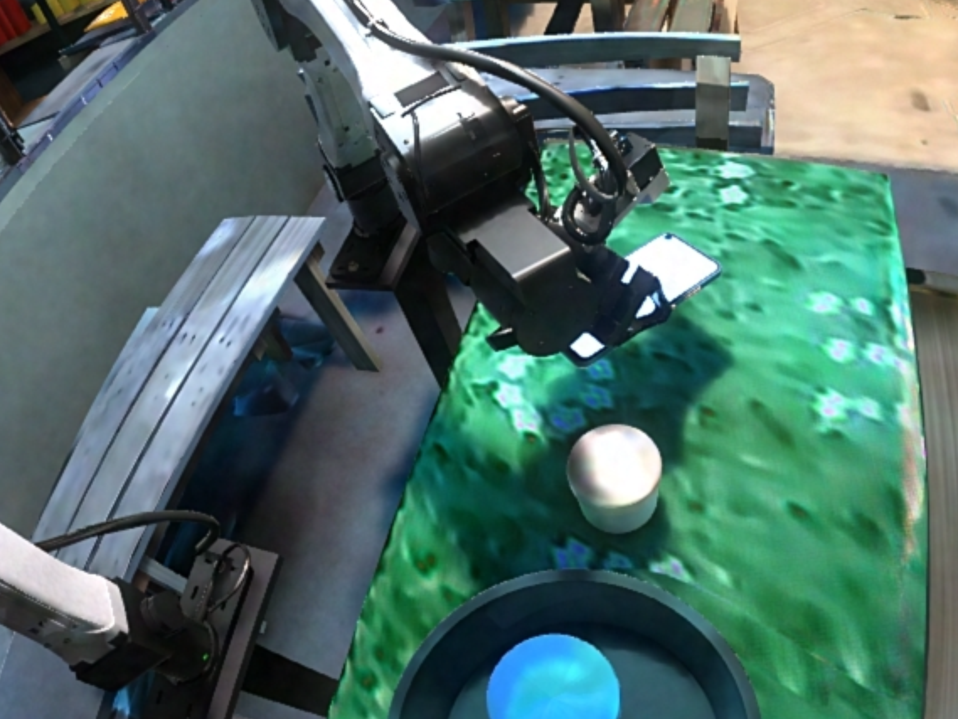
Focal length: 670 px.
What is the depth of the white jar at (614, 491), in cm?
57.2
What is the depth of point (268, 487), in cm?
133.1
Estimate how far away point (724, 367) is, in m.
0.64
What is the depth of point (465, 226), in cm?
38.2
